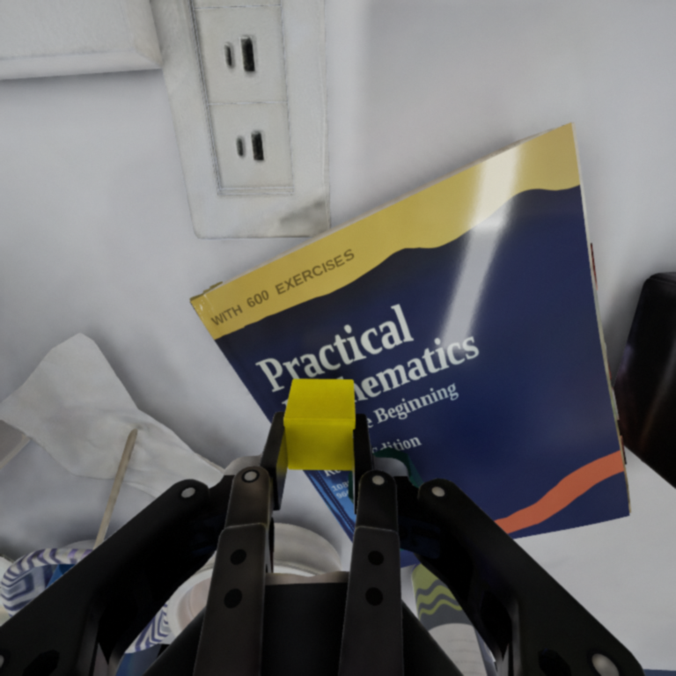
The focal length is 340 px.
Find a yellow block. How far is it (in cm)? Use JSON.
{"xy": [312, 426], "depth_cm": 14.0}
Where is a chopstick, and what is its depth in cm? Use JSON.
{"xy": [128, 448], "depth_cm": 24.5}
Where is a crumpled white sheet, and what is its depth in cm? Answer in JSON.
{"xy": [75, 378], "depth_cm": 21.1}
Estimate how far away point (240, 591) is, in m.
0.074
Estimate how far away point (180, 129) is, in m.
0.176
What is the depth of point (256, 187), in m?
0.187
